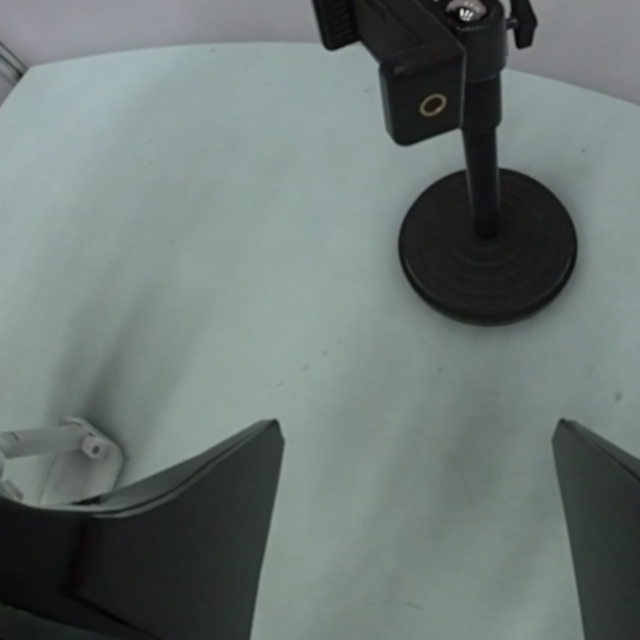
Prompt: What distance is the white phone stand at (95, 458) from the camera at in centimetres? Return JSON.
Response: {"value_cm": 33.7}

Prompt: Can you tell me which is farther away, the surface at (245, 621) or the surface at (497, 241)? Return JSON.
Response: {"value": "surface at (497, 241)"}

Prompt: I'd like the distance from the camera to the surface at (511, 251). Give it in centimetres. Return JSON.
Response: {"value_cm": 27.5}

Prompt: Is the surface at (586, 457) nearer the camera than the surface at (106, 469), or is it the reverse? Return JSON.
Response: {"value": "surface at (586, 457)"}

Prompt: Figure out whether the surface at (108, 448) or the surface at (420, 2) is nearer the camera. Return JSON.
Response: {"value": "surface at (420, 2)"}

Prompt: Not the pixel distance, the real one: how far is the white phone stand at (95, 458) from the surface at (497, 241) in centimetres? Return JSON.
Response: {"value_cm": 31.4}

